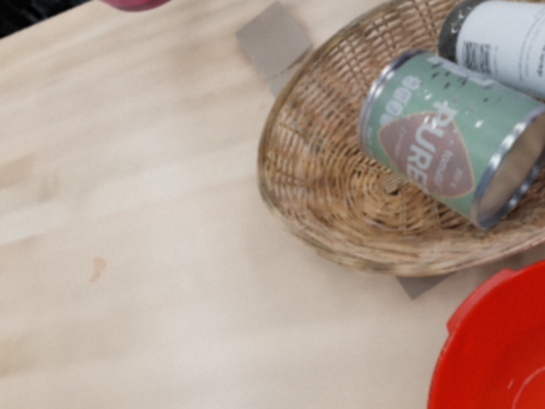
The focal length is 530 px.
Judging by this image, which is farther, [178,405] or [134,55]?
[134,55]

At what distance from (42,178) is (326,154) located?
259 millimetres

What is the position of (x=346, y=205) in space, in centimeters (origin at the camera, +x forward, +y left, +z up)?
(31.7, -4.5, 0.0)

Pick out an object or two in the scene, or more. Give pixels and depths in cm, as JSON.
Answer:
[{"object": "cardboard strip", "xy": [273, 36], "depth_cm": 38.8}, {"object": "brown wicker basket", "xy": [357, 248], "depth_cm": 27.5}]

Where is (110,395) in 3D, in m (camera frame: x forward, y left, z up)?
(0.350, 0.104, -0.123)

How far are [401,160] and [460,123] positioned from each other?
0.120 ft

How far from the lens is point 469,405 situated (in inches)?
9.64

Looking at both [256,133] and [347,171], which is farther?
[256,133]

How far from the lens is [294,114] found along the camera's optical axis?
1.020 feet

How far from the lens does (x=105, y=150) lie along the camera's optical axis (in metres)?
0.429

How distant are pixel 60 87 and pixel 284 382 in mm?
336

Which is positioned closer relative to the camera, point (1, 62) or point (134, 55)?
point (134, 55)

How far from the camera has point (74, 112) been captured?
1.509 ft

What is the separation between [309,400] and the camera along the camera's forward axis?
299 mm

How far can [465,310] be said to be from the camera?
0.214 m

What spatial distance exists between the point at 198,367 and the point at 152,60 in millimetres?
255

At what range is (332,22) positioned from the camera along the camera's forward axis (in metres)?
0.383

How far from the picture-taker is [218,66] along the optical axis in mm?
413
